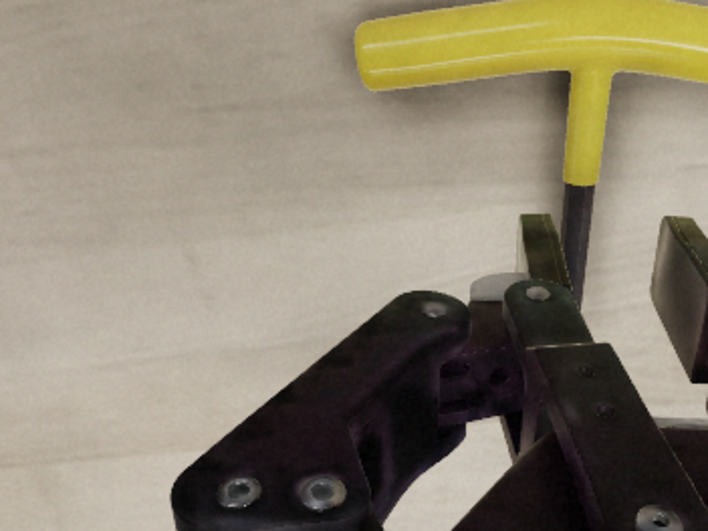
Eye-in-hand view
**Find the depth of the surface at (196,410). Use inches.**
I'd say 10.8 inches.

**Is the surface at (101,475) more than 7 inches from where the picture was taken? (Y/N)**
Y

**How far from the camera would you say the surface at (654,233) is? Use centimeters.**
It's roughly 22.1 centimeters from the lens.

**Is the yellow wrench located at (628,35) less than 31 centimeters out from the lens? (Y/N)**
Y

